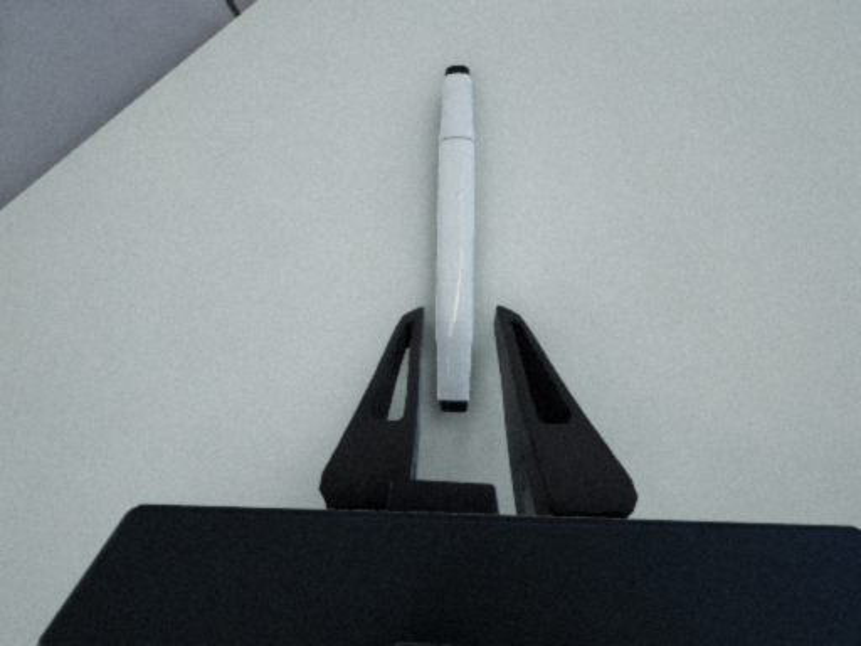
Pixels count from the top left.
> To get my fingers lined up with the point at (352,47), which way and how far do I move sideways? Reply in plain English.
The left/right gap between the gripper fingers and the point at (352,47) measures 2.1 inches left.
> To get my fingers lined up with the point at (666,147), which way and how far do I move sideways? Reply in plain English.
The left/right gap between the gripper fingers and the point at (666,147) measures 3.8 inches right.
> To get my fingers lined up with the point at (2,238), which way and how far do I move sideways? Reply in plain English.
The left/right gap between the gripper fingers and the point at (2,238) measures 8.8 inches left.
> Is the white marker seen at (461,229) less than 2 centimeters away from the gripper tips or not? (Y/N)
N
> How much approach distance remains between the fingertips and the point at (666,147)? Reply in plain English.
Along the tool axis, the point at (666,147) sits beyond the tool tip by 3.0 inches.
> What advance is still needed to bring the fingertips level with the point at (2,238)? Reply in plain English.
The forward offset of the point at (2,238) from the gripper's fingertips along the tool axis is 2.1 inches.
